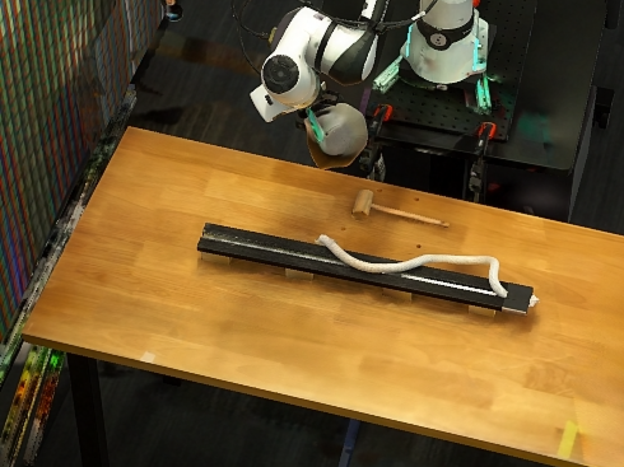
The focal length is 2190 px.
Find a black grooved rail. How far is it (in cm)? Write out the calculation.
Position in the image: (427, 279)
Edges: (199, 240), (533, 306)
Size in pixels = sqrt((533 - 199)**2 + (306 - 240)**2) = 340 px
Physical size ~ 67.7 cm
Depth = focal length * physical size / size in pixels = 2190 * 67.7 / 340 = 436.1 cm
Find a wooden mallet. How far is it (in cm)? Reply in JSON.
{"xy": [361, 214], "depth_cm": 447.2}
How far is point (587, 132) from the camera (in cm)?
478.6
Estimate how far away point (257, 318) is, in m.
4.304
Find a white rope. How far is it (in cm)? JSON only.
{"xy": [480, 258], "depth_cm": 438.1}
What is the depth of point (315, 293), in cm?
435.6
